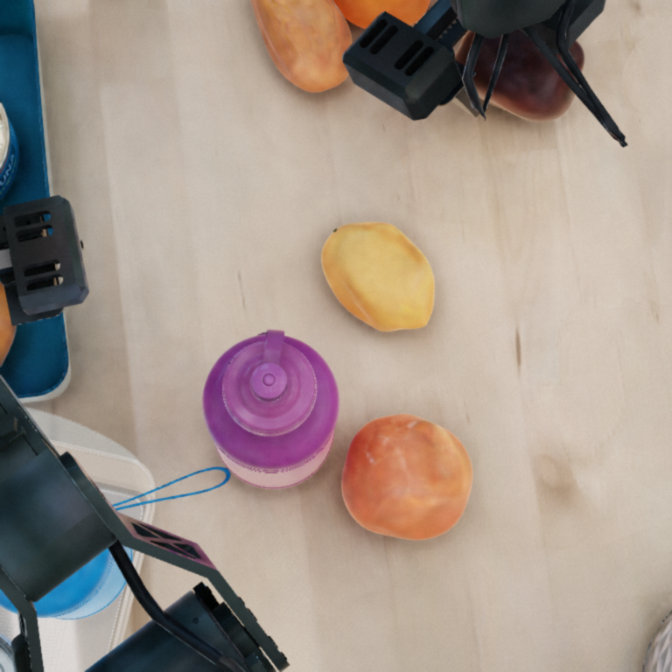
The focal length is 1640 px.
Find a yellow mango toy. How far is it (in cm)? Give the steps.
Pixel: (358, 277)
Edges: (372, 221), (384, 331)
Size in pixels = √((384 − 372)² + (331 − 221)²) = 111 px
Real size ≈ 6.6 cm
Distance from the camera = focal length × real size ÷ size in pixels = 1640 × 6.6 ÷ 111 = 97.5 cm
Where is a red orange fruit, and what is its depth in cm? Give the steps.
Pixel: (421, 457)
Edges: (345, 461), (469, 492)
Size in pixels = √((469 − 345)² + (492 − 461)²) = 128 px
Real size ≈ 7.3 cm
Distance from the camera = focal length × real size ÷ size in pixels = 1640 × 7.3 ÷ 128 = 93.5 cm
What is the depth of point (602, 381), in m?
1.00
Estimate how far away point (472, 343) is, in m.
1.01
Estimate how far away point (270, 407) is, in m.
0.81
